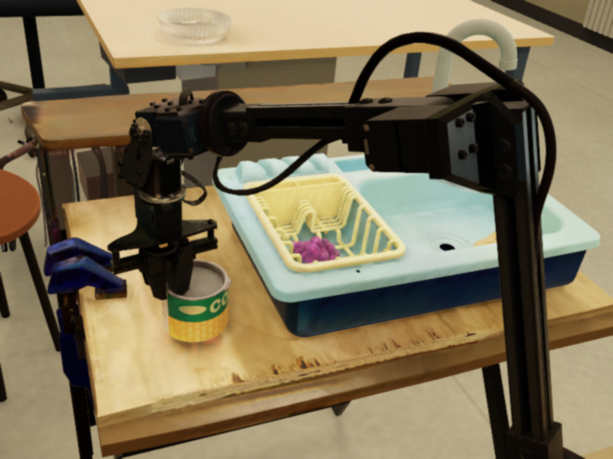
(1) Measure the straight-line distance from the can @ column 187, row 325 to the clear bowl @ column 202, row 31.
Options: 106 cm | 55 cm
Solution: 106 cm
(2) Depth reading at the clear bowl @ column 202, row 31?
Options: 280 cm | 154 cm
Solution: 154 cm
(3) Which sits in front relative to the camera, the stool @ column 12, row 220 or the gray faucet @ column 460, row 33?
Options: the stool | the gray faucet
Solution: the gray faucet
(4) What's the camera depth reading for the yellow dish rack @ column 315, row 194?
Options: 42 cm | 79 cm
Solution: 79 cm
(5) Find the depth of the blue clamp @ column 72, row 269.
Options: 25 cm | 15 cm | 42 cm | 70 cm
Solution: 70 cm
(6) What's the straight distance from the point at column 546, row 283 over to the stool @ column 12, row 220?
Options: 108 cm | 50 cm
Solution: 108 cm
